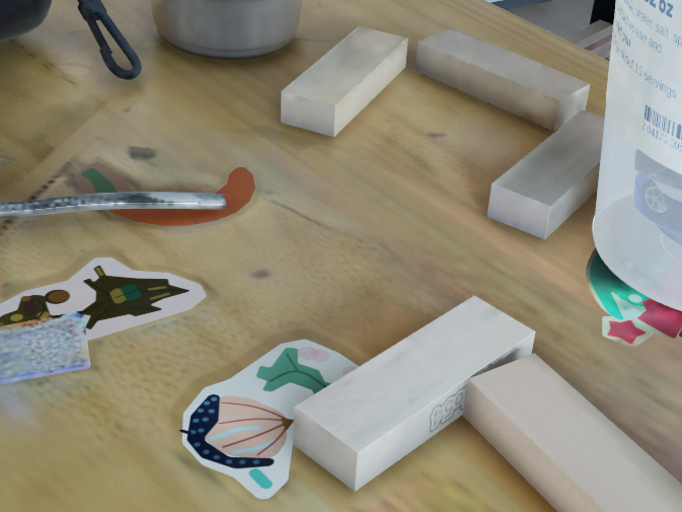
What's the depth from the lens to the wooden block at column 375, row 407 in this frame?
around 11.8in
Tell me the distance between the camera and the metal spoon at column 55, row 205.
around 15.2in
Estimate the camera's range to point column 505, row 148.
around 17.9in
